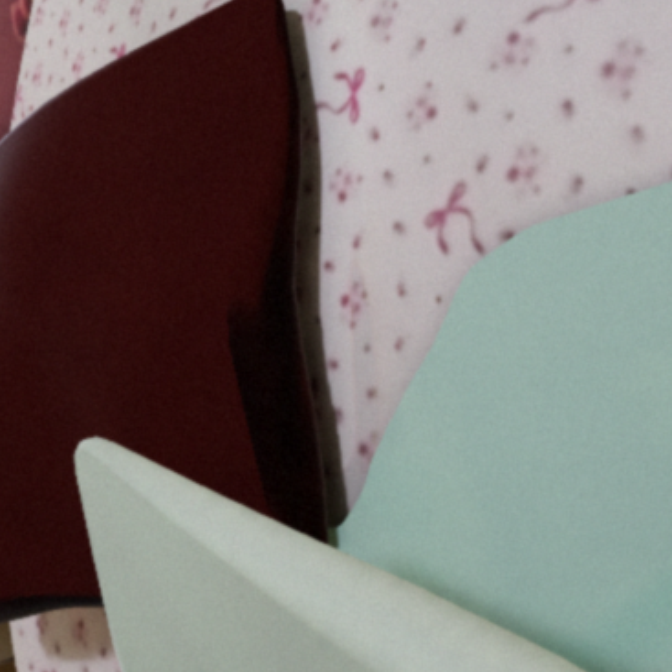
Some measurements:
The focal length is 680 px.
Of the point at (400, 597) and the point at (204, 33), the one in front from the camera's view is the point at (400, 597).
Of the point at (484, 348) and the point at (350, 453), the one in front from the camera's view is the point at (484, 348).
Of the point at (649, 489) and the point at (260, 118), the one in front from the camera's view is the point at (649, 489).
The z-distance from the camera to the point at (205, 374) is 271 mm.
From the point at (350, 453) to the point at (649, 489) it is 121 mm.
